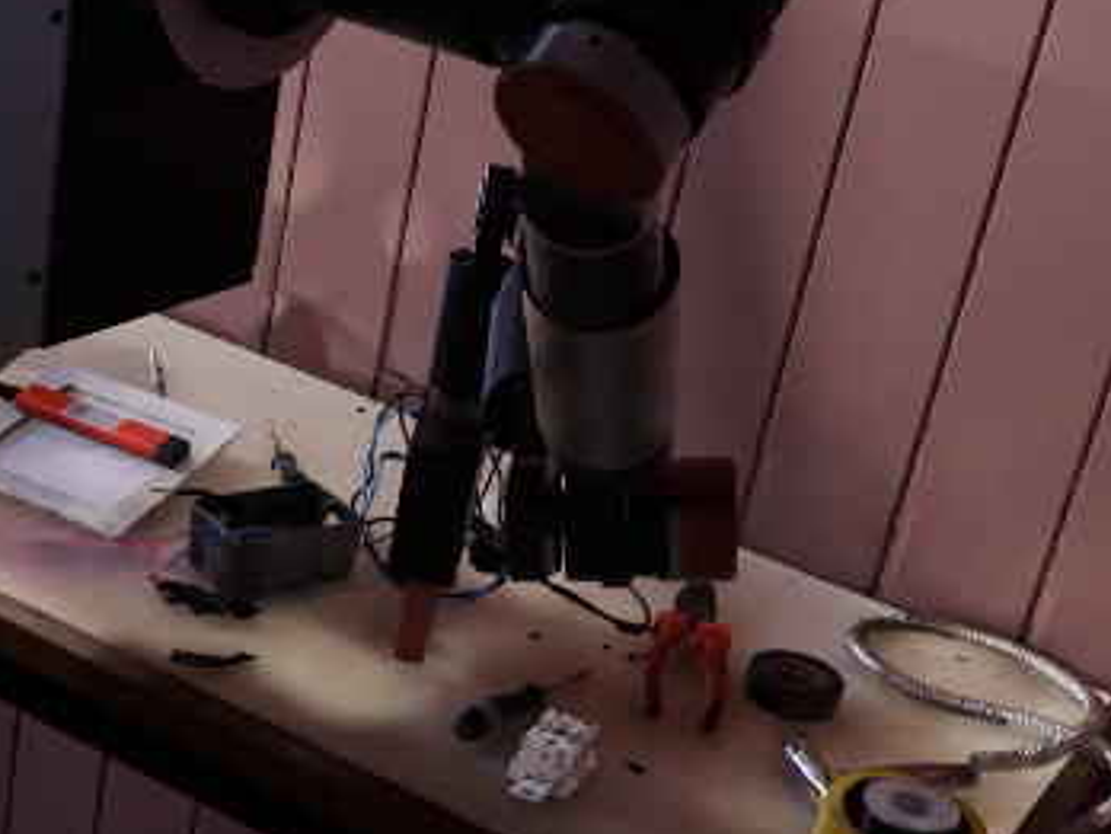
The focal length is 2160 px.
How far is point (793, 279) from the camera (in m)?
1.58
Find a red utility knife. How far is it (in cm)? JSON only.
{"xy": [84, 417], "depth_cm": 159.8}
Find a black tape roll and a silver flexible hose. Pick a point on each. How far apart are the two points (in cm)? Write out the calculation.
Black tape roll: at (812, 698), depth ≈ 143.1 cm
Silver flexible hose: at (1080, 816), depth ≈ 142.9 cm
Difference in the image plane ≈ 19.3 cm
Depth difference = 143.1 − 142.9 = 0.2 cm
Distance = √(difference in the image plane² + depth difference²) = √(19.3² + 0.2²) = 19.3 cm
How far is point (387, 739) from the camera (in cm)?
134.0
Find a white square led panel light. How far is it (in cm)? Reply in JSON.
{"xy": [43, 477], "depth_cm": 157.0}
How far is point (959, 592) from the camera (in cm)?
158.5
